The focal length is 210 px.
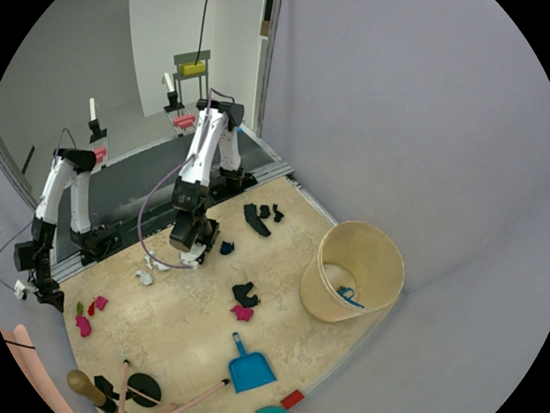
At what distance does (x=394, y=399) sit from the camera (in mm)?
202

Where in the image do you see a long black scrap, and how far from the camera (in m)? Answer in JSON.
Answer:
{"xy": [261, 227], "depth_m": 0.728}

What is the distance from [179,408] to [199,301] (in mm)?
337

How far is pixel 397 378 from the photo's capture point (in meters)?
0.25

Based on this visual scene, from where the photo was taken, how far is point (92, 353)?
35.5cm

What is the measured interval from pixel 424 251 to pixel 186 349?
790 mm

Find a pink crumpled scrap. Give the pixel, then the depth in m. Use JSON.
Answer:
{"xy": [245, 314], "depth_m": 0.540}

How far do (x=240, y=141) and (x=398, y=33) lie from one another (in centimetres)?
88.1

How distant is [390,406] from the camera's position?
189 millimetres

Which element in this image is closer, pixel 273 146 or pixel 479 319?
pixel 479 319

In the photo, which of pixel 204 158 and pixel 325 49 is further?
pixel 325 49

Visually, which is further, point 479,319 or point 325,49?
point 325,49

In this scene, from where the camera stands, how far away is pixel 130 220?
675 mm

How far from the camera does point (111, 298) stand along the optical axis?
0.49 m

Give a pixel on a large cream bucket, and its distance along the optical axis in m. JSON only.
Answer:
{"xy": [346, 243], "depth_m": 0.590}

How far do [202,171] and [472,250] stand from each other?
29.50 inches

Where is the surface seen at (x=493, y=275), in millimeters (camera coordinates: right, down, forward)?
(455, 142, 241)

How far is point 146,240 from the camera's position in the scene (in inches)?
25.49

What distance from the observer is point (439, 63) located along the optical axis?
0.974 ft

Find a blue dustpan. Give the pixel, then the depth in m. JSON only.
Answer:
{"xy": [245, 377], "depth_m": 0.435}

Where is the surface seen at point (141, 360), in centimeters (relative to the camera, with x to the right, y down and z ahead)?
(-39.1, 44.9, 40.2)
